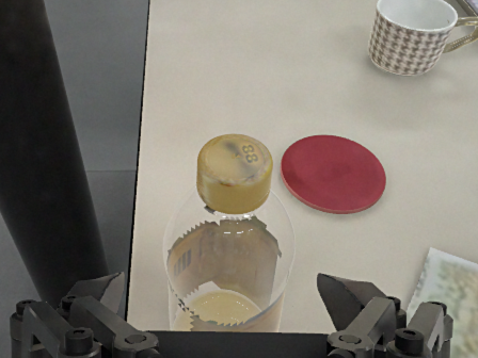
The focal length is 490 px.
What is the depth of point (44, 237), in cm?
69.1
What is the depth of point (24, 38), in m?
0.493
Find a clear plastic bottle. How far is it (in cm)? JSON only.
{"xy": [225, 275], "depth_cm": 19.9}
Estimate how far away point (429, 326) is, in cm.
12.8
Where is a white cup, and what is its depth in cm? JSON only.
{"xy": [398, 44], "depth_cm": 49.3}
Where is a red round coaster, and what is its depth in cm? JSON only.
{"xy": [307, 166], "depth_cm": 42.4}
